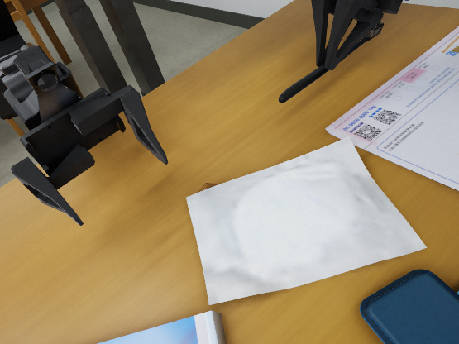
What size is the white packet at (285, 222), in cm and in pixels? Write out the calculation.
Real span ≈ 18.7 cm
Opposite edges: (198, 248), (384, 193)
Span in the image = √((384 - 198)² + (248 - 193)²) = 194 px
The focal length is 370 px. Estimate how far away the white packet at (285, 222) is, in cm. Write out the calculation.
Distance = focal length · real span / span in the image = 370 · 18.7 / 194 = 35.7 cm
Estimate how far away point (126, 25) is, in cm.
81.7
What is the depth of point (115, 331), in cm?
33.3
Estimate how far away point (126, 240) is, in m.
0.409
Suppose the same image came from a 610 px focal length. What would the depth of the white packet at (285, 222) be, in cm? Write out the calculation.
Distance = focal length · real span / span in the image = 610 · 18.7 / 194 = 58.8 cm
